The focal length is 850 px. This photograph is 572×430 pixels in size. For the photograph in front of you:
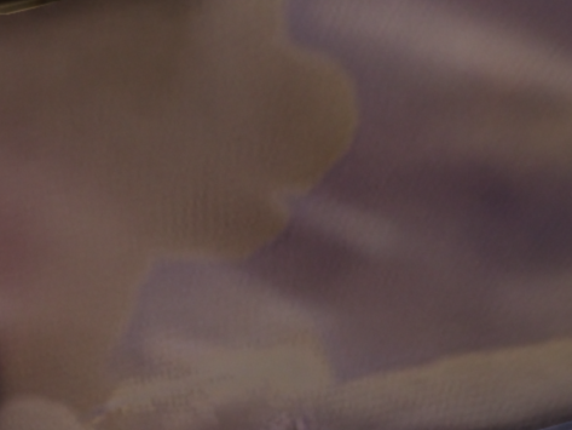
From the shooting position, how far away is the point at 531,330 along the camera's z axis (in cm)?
26.8

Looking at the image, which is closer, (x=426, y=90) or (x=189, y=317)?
(x=426, y=90)

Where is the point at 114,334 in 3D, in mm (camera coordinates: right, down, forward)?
(-54, 38, 269)

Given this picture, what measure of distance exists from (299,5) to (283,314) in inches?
3.71

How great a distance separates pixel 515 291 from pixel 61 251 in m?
0.142

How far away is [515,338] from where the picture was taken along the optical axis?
26.9 centimetres

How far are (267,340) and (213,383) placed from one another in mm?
23

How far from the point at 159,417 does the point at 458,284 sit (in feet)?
0.350

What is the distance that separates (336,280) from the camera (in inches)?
10.38

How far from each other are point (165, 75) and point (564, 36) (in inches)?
4.54

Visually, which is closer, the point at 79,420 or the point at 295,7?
the point at 295,7

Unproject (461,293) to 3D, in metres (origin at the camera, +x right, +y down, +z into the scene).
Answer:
(0.055, 0.025, 0.265)

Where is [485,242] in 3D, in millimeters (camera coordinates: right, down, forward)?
(62, 9, 260)

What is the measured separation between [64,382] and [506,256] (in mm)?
146

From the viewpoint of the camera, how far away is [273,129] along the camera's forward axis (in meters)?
0.251

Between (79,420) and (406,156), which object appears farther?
(79,420)

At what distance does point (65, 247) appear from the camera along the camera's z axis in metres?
0.261

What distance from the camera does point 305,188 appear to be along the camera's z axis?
25.6cm

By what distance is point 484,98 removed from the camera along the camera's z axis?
0.813 feet

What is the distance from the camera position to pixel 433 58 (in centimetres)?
24.5

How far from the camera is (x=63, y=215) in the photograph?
258mm
